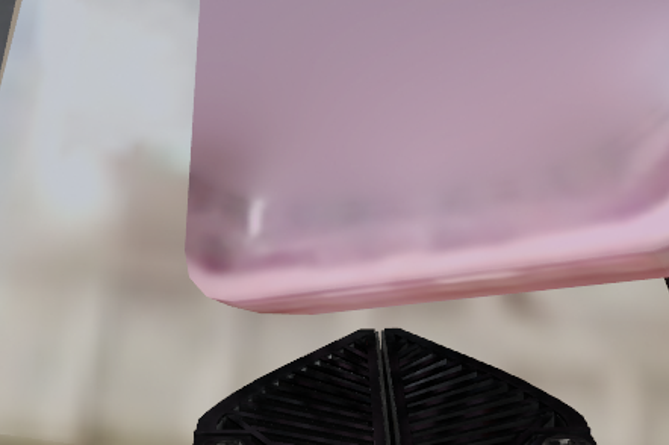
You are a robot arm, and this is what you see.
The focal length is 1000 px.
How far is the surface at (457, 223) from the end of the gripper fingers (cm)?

3.6 cm

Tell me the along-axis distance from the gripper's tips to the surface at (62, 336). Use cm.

3.3 cm

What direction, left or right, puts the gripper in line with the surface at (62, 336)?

Left

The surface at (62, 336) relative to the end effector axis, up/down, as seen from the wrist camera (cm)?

Up 0.1 cm

